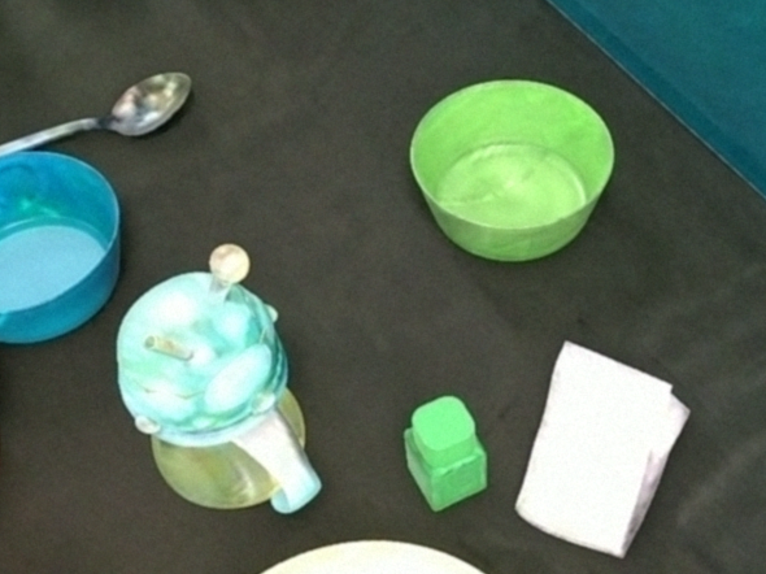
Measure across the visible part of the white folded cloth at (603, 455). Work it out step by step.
Physical size ≈ 6.8 cm
Edge pixels: (538, 428), (659, 479)
Size in the image = √((659 − 538)² + (479 − 428)²) = 131 px
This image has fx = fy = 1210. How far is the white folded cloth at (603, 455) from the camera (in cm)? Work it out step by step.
Distance = focal length × physical size / size in the image = 1210 × 6.8 / 131 = 62.8 cm
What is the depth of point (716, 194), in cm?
73.0
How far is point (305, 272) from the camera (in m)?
0.701
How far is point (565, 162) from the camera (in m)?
0.739
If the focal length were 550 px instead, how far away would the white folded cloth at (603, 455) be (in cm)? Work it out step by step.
Distance = focal length × physical size / size in the image = 550 × 6.8 / 131 = 28.5 cm
